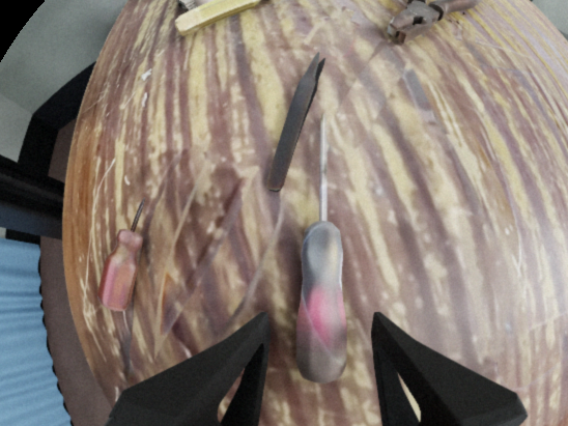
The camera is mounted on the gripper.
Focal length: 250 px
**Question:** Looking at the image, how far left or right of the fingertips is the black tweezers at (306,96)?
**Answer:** left by 0.4 inches

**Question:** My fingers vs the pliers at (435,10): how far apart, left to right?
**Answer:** right by 4.0 inches

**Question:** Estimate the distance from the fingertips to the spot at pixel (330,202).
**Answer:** 2.4 inches

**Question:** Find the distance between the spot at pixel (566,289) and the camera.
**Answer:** 4.8 inches

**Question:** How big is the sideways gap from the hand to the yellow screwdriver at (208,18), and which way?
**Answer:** left by 4.0 inches

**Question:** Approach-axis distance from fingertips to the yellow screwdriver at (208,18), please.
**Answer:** 5.0 inches

